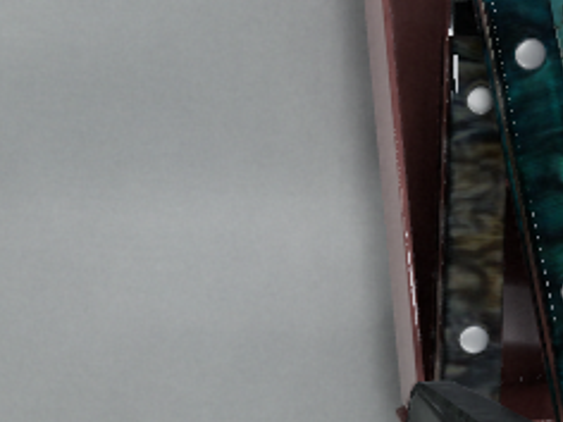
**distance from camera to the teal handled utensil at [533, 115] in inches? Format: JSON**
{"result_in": 10.3}

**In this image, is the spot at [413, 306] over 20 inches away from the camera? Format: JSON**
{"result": false}

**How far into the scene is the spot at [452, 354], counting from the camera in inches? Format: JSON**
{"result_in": 10.7}

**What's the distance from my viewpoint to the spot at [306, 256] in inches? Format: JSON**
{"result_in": 11.6}

